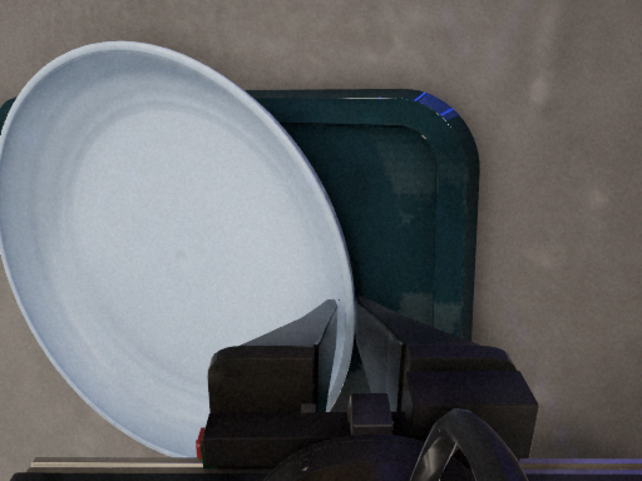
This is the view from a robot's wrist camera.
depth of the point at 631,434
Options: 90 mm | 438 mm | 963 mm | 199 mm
199 mm

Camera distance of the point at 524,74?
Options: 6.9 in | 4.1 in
6.9 in

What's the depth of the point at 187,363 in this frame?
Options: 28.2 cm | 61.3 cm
28.2 cm

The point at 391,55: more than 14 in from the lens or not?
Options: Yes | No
No

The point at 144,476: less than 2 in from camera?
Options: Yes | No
No

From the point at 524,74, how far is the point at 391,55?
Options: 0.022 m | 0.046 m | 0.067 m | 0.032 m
0.046 m

